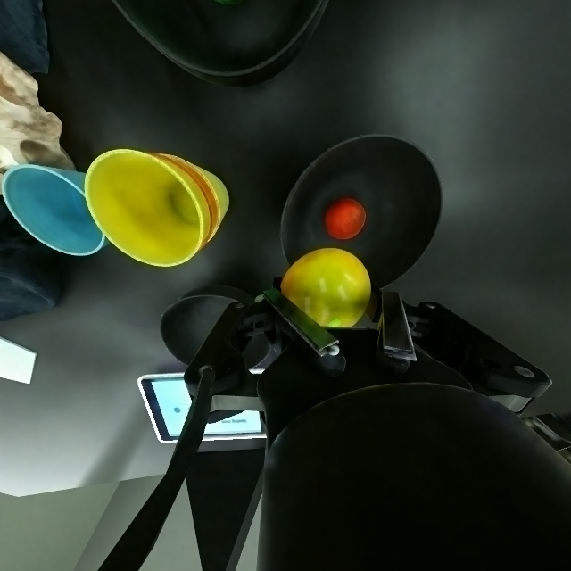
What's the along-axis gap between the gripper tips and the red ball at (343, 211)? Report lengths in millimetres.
70 mm

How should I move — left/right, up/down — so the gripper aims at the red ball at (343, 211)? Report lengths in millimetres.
35 mm to the right, 60 mm up

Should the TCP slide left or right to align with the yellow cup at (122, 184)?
left

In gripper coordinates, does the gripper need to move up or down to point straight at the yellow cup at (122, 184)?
up

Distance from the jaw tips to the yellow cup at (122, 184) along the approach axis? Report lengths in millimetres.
7 mm

